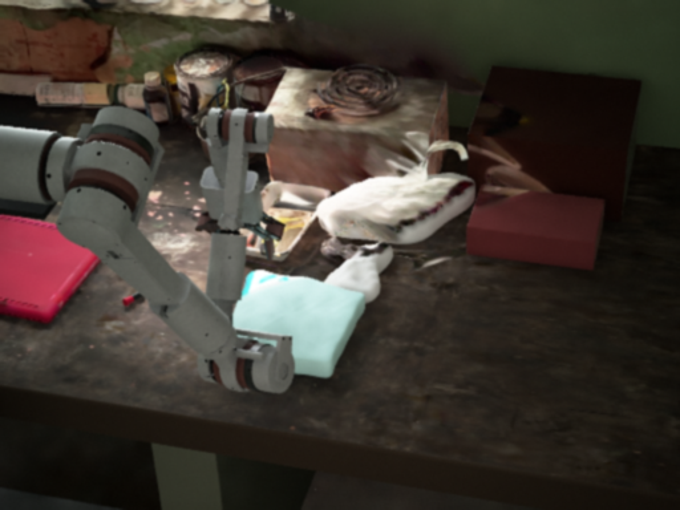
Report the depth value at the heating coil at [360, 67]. 2.70 metres
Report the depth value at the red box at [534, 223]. 2.46 metres
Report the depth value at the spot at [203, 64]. 2.79 metres
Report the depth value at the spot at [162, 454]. 2.49 metres
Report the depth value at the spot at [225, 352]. 2.01 metres
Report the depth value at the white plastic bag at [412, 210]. 2.50 metres
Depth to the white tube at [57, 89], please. 2.93 metres
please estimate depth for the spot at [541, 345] 2.30 metres
